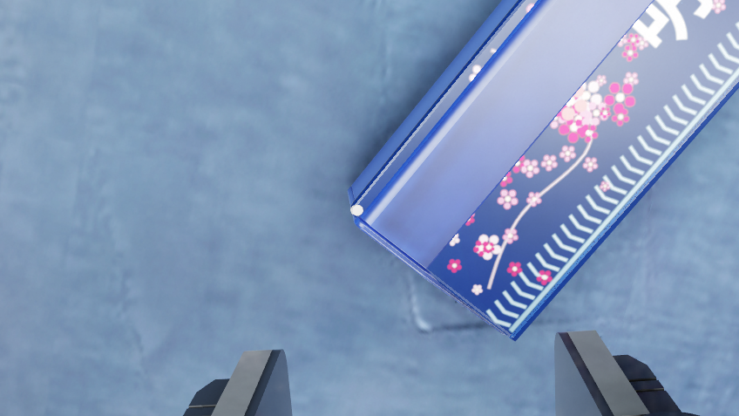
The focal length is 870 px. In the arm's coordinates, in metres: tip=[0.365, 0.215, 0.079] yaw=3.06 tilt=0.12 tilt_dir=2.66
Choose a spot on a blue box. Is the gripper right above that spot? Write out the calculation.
Blue box: at (633, 4)
Where the gripper would land: (377, 241)
Gap right in the image: about 0.061 m
Gap up in the image: about 0.062 m
Image right, in the arm's axes = (cos(yaw), sin(yaw)) = (cos(3.06), sin(3.06)) = (-0.997, 0.082)
Image up, in the arm's axes = (-sin(yaw), cos(yaw)) = (-0.082, -0.997)
Move = gap right * image right + gap up * image up = 0.061 * (-0.997, 0.082) + 0.062 * (-0.082, -0.997) = (-0.066, -0.057) m
Target = tip + move = (0.365, 0.215) + (-0.066, -0.057) = (0.299, 0.158) m
Length of the move = sqrt((-0.066)^2 + (-0.057)^2) = 0.087 m
Lined up (within 0.02 m)? 0.087 >= 0.02, so no
